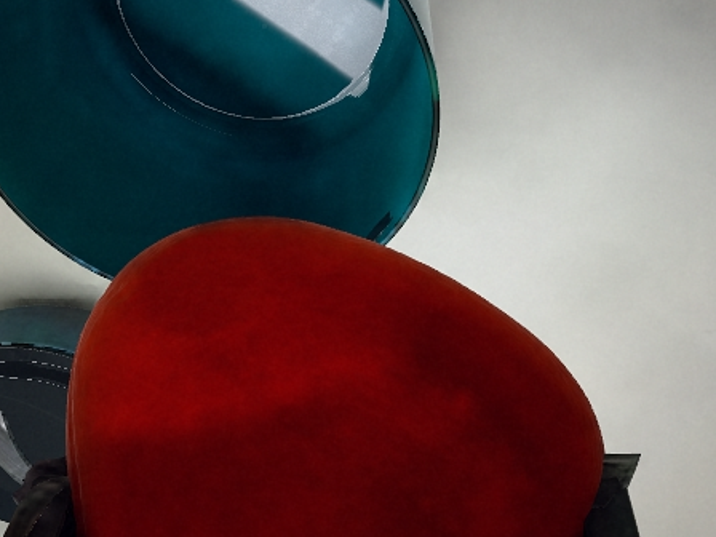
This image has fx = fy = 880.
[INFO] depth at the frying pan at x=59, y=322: 34 centimeters
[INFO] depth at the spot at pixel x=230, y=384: 10 centimeters
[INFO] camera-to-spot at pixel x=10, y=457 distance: 35 centimeters
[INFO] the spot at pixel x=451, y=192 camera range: 31 centimeters
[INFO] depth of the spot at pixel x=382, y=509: 10 centimeters
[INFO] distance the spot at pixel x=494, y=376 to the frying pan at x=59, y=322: 27 centimeters
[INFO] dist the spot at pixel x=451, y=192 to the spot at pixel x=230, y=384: 22 centimeters
